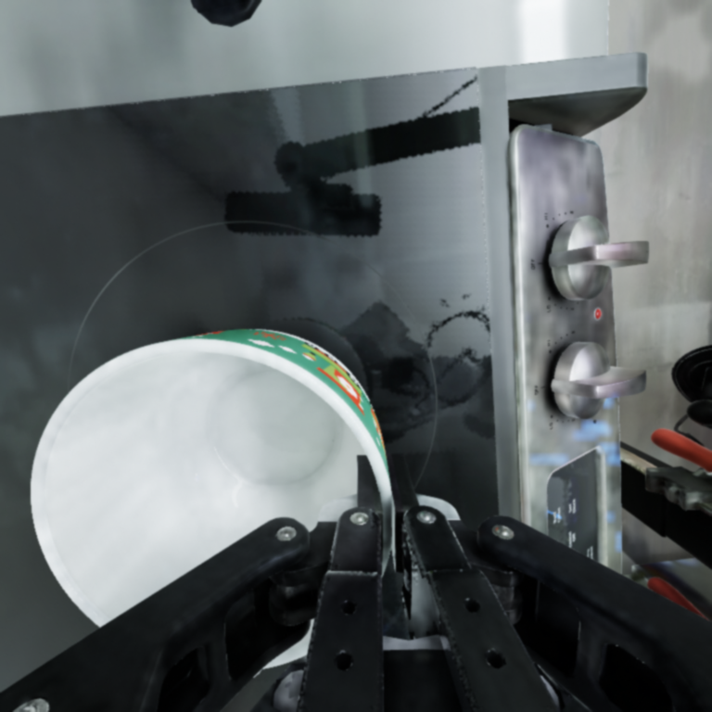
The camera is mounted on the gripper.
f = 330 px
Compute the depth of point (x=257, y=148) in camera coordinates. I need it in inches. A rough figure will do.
approx. 7 inches
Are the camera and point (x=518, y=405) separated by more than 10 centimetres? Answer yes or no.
yes
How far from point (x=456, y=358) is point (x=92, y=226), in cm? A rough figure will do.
approx. 23 centimetres
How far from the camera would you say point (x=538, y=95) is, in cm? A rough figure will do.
approx. 19 centimetres
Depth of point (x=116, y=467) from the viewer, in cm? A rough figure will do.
approx. 14 centimetres
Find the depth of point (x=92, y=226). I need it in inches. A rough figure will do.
approx. 8 inches
